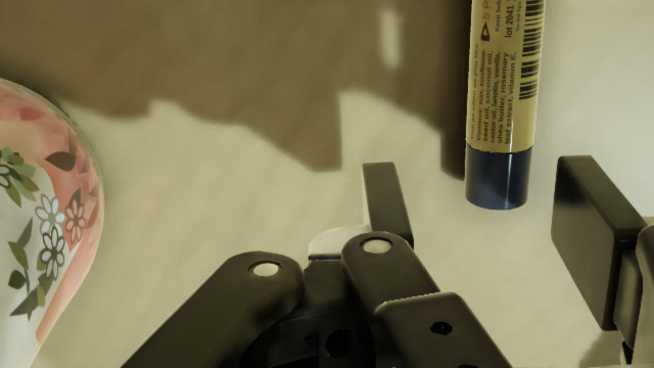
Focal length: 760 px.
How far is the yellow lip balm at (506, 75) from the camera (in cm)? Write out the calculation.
Physical size: about 1.6 cm
Endpoints: (469, 74), (539, 77)
Size in the image = sqrt((539 - 469)^2 + (77 - 74)^2) = 70 px
Distance = focal length * physical size / size in the image = 760 * 1.6 / 70 = 17.4 cm
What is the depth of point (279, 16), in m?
0.178
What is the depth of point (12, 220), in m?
0.141
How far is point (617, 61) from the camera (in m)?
0.182
